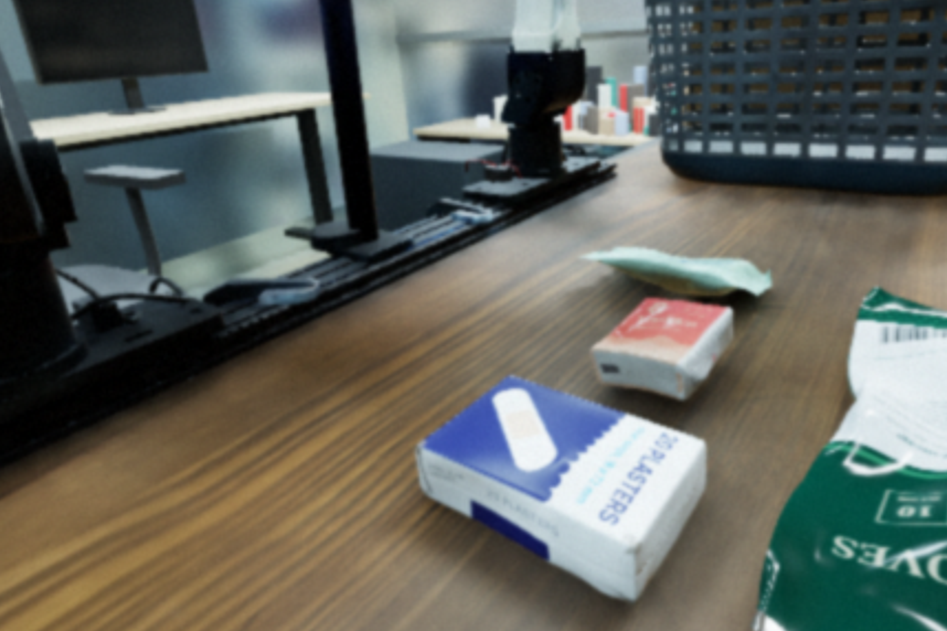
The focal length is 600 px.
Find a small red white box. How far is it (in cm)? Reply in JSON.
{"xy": [667, 349], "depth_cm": 30.9}
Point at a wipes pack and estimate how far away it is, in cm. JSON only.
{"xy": [676, 274], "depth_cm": 41.4}
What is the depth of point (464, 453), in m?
0.244
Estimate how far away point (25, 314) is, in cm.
29.5
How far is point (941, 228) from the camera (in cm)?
55.3
